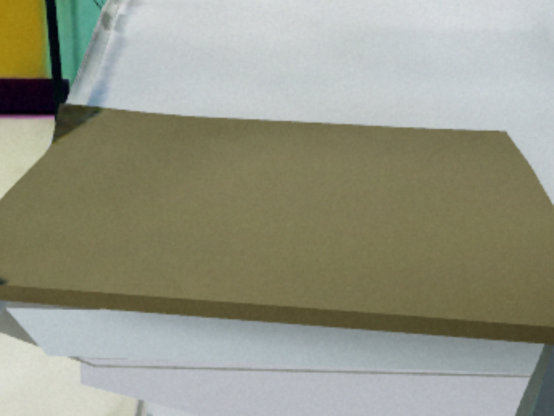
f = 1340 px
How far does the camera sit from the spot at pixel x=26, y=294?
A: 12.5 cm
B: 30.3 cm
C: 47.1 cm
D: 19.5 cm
C
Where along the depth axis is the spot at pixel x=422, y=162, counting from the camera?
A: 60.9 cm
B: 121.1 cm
A
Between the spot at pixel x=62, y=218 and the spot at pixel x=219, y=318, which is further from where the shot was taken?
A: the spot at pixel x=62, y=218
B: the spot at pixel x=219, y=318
A
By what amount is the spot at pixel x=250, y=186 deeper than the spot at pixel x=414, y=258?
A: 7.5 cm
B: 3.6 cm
A
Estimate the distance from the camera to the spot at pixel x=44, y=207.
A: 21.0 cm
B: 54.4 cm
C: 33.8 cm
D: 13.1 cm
B
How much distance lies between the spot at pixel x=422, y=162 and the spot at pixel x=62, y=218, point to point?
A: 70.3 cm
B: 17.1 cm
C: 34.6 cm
B
